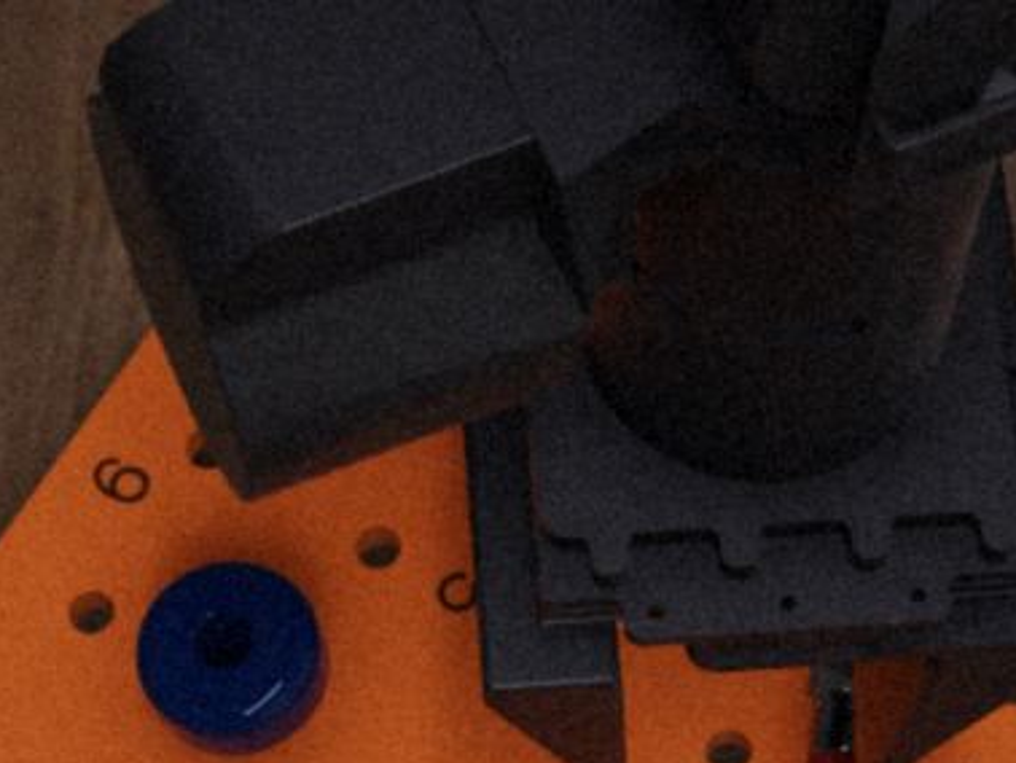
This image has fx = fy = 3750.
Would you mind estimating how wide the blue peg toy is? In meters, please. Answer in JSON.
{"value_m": 0.03}
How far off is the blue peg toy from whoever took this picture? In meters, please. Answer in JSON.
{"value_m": 0.67}
